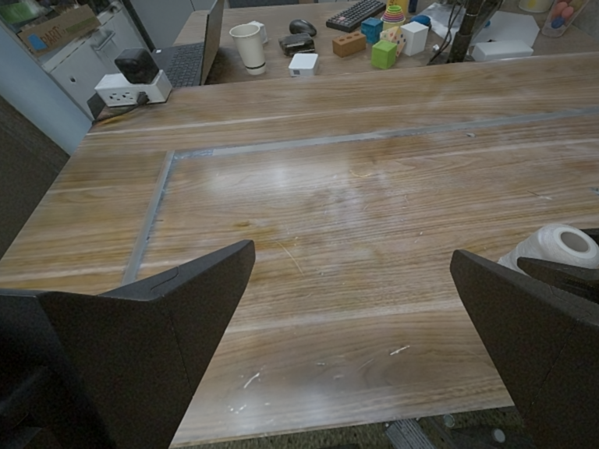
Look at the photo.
Between the black keyboard at (341, 21) and the cream cup at (254, 62), the lens is nearest to the cream cup.
As the crow flies, the cream cup at (254, 62) to the clear container at (560, 16) is 98.9 cm.
Taking the white power strip at (128, 95) as the reference, the white small box at (310, 66) is farther away by 9.7 cm.
The nearer to the camera, of the black power adapter at (132, 70) and the clear container at (560, 16), is the black power adapter.
Between the spot at (475, 426) and the spot at (368, 391), the greater distance from the camera belongs to the spot at (475, 426).
Along the optical axis, the spot at (281, 15) lies beyond the spot at (182, 105) by 40.3 cm.
